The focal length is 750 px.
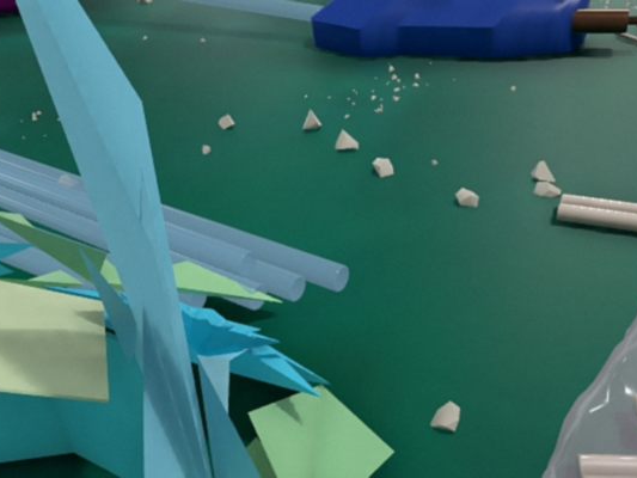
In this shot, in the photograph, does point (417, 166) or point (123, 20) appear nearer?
point (417, 166)

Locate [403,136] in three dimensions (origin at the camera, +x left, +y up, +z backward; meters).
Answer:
(-0.028, 0.034, -0.252)

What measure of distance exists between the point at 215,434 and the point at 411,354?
74mm

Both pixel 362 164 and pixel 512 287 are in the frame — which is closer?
pixel 512 287

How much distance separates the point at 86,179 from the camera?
0.242ft

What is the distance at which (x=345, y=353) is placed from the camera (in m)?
0.175

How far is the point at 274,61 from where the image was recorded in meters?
0.314

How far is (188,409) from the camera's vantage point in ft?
0.278

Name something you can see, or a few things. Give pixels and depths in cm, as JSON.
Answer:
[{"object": "light blue stick", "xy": [77, 200], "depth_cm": 21.8}]

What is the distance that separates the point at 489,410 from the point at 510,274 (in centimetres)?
4.5

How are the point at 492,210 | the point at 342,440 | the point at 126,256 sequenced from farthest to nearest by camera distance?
1. the point at 492,210
2. the point at 342,440
3. the point at 126,256

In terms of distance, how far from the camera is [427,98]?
10.69 inches

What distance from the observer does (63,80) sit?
63mm

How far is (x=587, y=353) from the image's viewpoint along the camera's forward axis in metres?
0.167

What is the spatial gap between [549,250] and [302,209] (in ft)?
0.234

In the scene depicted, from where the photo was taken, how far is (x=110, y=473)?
15.5 centimetres

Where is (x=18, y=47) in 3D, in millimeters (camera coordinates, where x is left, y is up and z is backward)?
(146, 93, -363)

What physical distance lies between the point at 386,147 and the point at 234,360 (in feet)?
0.405
